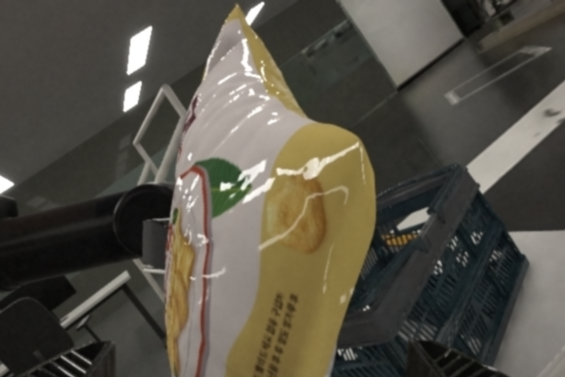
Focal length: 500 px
Question: Compute the lateral displacement of the point at [433, 303] from the center of the fingertips.
Answer: right: 18.7 cm

Question: Compute the distance along the gripper's forward axis from the finger tips to the point at [433, 303].
Answer: around 32.0 cm

Question: Can you confirm the point at [114, 249] lies to the right of the end effector? Write 1 for yes and 0 for no.
Answer: 0

